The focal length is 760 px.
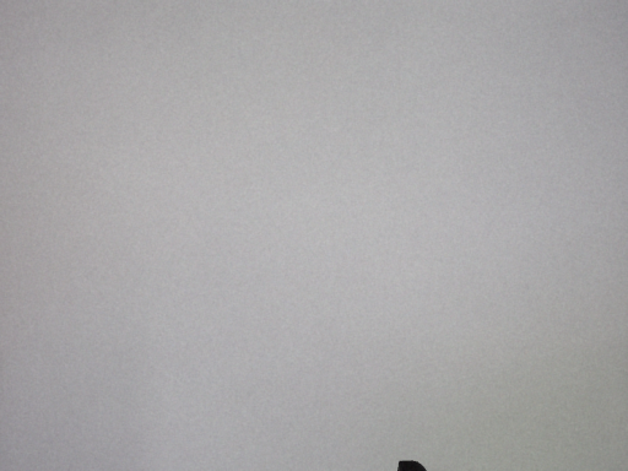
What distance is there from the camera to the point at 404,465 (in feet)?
0.34
